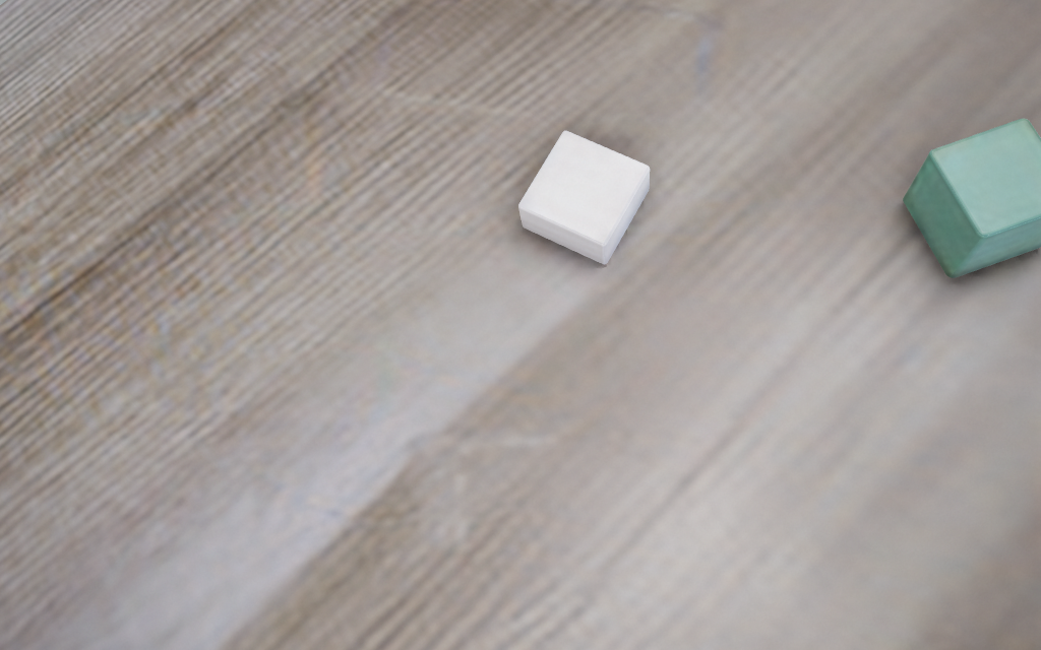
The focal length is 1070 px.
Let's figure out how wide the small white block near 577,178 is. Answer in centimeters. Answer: 3.2
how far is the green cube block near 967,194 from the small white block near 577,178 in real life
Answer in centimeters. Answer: 10.9
